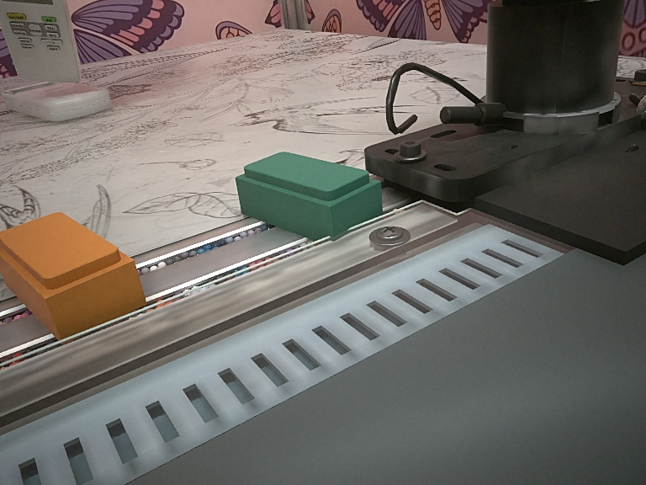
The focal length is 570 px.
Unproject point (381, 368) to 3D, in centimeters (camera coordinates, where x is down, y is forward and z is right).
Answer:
(3.5, 15.7, 1.6)

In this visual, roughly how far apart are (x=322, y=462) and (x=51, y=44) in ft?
1.506

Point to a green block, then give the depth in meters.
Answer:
(327, 198), 0.231 meters

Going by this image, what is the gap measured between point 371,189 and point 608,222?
0.301 feet

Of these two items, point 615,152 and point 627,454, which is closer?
point 627,454

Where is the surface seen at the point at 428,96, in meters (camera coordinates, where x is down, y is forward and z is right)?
(-0.117, 0.454, 0.084)

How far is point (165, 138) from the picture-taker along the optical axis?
1.387 ft

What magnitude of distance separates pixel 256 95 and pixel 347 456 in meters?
0.440

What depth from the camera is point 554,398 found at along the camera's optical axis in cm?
14.0

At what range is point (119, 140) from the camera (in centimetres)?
43.2

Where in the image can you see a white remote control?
(44,95)

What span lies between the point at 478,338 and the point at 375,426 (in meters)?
0.045

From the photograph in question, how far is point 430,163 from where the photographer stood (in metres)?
0.256

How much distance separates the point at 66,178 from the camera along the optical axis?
36.2cm

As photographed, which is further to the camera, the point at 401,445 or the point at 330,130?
the point at 330,130

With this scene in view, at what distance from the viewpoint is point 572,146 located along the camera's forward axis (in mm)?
266

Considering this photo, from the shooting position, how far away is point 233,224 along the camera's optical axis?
0.881 feet

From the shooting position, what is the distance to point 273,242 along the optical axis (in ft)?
0.810

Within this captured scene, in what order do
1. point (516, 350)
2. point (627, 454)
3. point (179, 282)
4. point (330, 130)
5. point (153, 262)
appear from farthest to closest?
point (330, 130)
point (153, 262)
point (179, 282)
point (516, 350)
point (627, 454)
